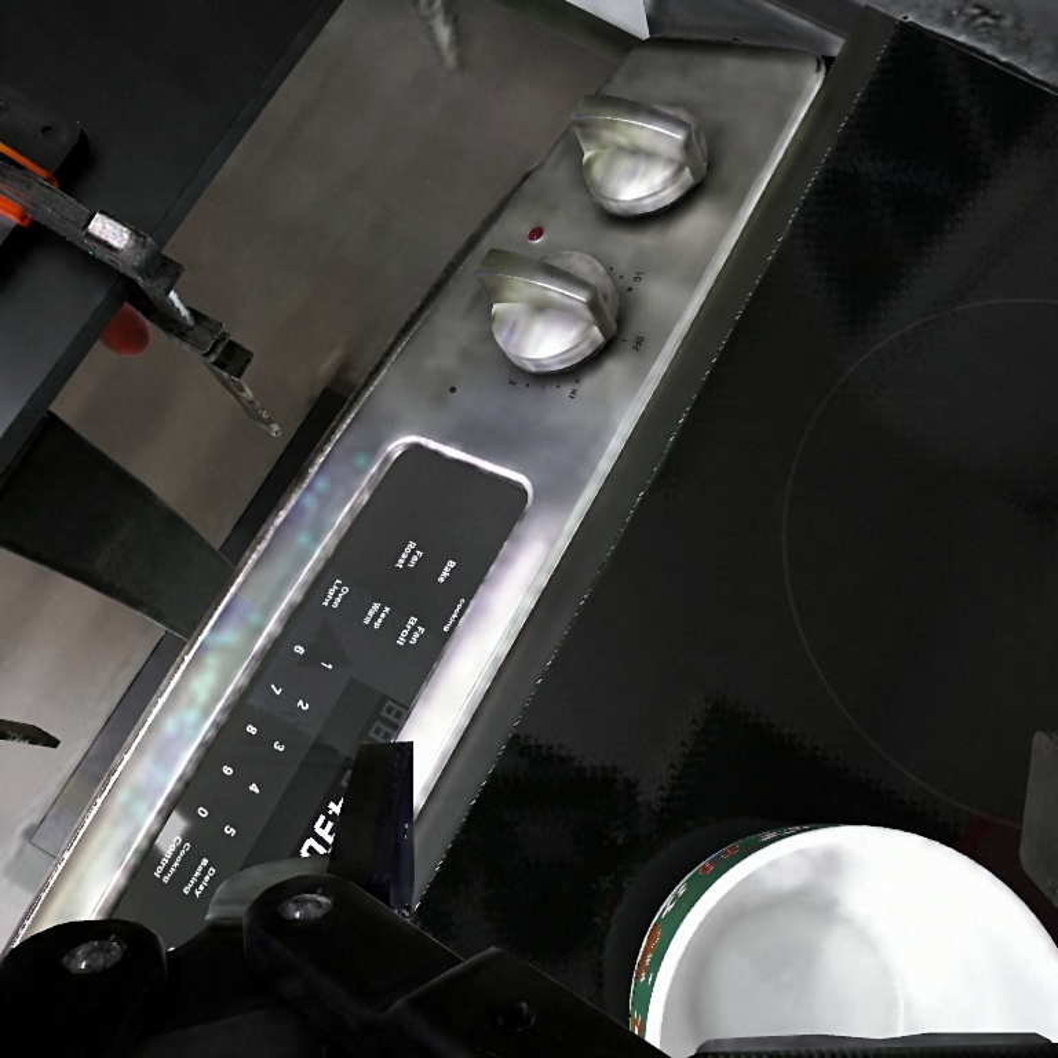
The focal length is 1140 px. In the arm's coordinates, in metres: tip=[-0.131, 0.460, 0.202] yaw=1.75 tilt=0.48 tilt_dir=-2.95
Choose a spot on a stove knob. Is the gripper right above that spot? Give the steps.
Stove knob: pixel (572, 316)
Going straight down, the gripper lands at: (583, 778)
Offset right in the image ~ 0.000 m
Offset up in the image ~ 0.176 m
Image right, in the arm's axes = (cos(yaw), sin(yaw)) = (cos(1.75), sin(1.75)) = (-0.178, 0.984)
Image up, in the arm's axes = (-sin(yaw), cos(yaw)) = (-0.984, -0.178)
Move = offset right * image right + offset up * image up = 0.000 * (-0.178, 0.984) + 0.176 * (-0.984, -0.178) = (-0.173, -0.031) m
Goal = tip + move = (-0.131, 0.460) + (-0.173, -0.031) = (-0.304, 0.429) m
Length of the move = sqrt((-0.173)**2 + (-0.031)**2) = 0.176 m
Lined up (within 0.02 m)? 0.176 >= 0.02, so no
